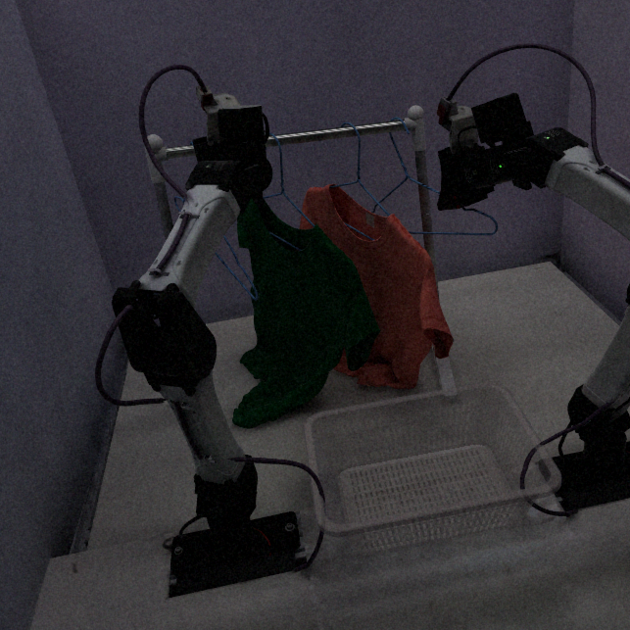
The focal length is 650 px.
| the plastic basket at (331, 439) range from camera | 3.7 ft |
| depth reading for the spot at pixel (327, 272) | 3.8 ft |
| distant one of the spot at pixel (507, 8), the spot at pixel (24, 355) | the spot at pixel (507, 8) |
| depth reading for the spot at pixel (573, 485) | 3.4 ft |
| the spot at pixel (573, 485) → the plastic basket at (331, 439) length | 1.3 ft |
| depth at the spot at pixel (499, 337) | 4.8 ft |
